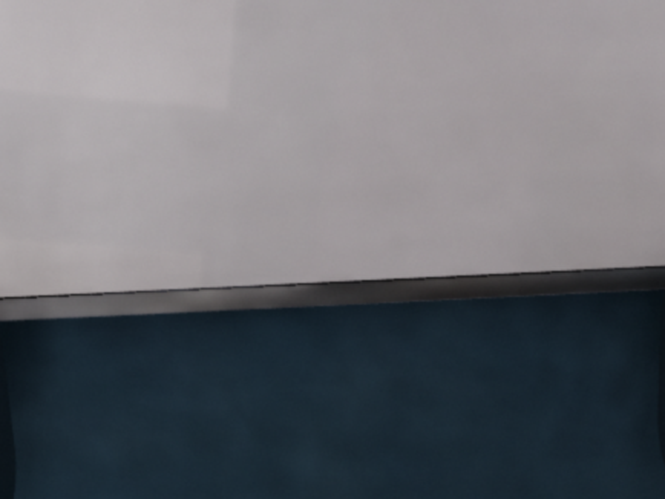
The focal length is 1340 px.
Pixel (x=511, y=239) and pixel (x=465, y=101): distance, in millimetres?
17 mm
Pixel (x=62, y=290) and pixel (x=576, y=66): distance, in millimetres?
58 mm
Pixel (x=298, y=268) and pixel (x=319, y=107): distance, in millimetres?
19 mm
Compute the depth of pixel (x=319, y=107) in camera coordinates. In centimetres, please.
13.4 cm
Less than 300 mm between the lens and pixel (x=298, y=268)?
yes
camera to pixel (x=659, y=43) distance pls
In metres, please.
0.132 m
